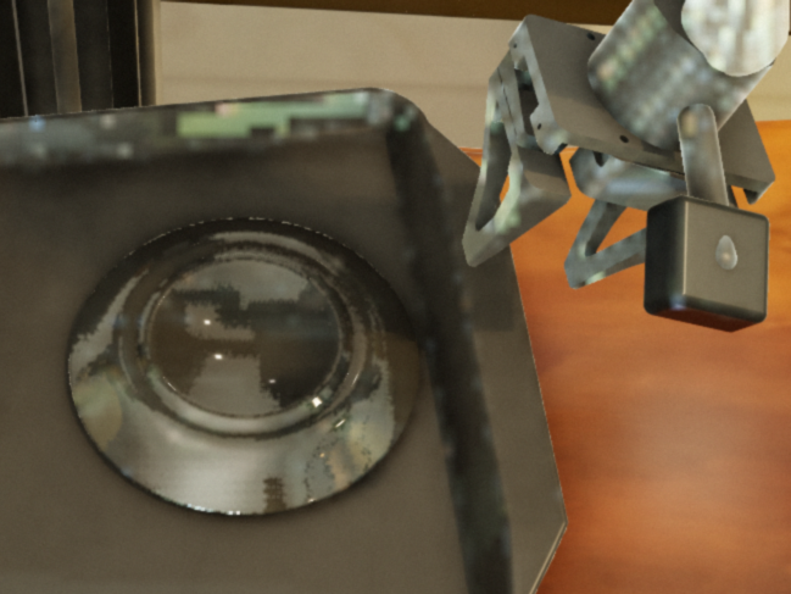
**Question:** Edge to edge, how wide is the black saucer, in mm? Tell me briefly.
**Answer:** I'd estimate 153mm.

